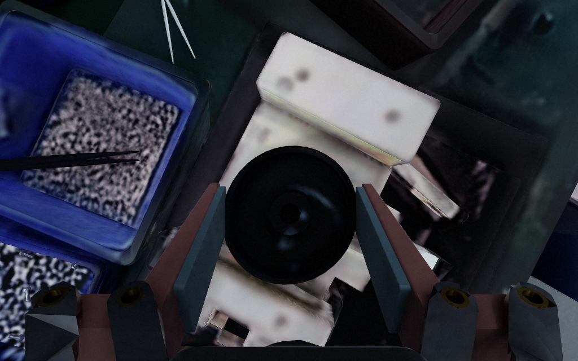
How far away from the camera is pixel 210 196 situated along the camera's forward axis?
12.2cm

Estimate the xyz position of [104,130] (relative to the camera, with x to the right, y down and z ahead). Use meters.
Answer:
(-0.149, -0.041, 0.237)

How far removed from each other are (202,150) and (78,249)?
11.4 centimetres

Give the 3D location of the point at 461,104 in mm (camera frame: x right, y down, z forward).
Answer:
(150, -67, 255)

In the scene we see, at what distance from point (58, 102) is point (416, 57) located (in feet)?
0.931

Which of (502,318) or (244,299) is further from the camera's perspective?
(244,299)

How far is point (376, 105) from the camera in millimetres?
149

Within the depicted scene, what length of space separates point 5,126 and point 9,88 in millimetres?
27

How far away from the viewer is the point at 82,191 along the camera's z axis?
9.20 inches

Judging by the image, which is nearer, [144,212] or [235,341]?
[235,341]

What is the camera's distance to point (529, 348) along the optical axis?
0.196ft

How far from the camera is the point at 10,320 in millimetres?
231

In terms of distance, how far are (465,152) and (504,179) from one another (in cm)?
3.5

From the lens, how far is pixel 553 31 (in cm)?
25.9

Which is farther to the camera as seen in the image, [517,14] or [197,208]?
[517,14]

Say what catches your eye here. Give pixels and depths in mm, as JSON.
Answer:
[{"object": "black disc", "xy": [310, 224], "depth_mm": 138}, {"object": "tweezers", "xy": [42, 162], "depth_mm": 207}, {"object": "blue bin", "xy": [44, 61], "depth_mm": 221}]

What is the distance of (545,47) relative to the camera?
0.846 ft

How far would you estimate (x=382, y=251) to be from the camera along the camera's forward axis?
94 millimetres
